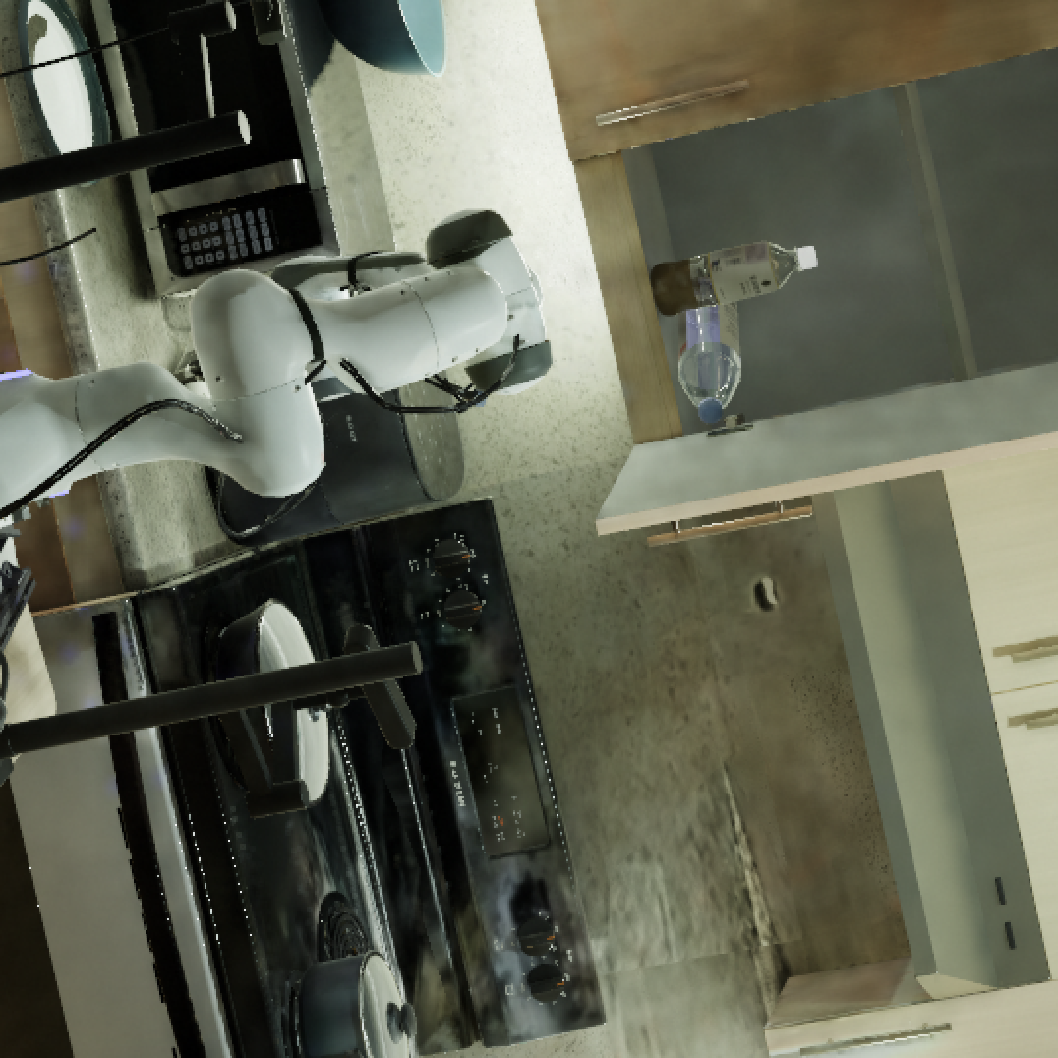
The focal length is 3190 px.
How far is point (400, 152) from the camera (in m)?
4.502
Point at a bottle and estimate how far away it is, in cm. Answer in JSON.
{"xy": [773, 270], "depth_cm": 414.2}
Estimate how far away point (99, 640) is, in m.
3.903
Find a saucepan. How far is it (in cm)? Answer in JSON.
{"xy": [335, 1041], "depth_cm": 400.7}
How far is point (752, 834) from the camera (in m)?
4.513
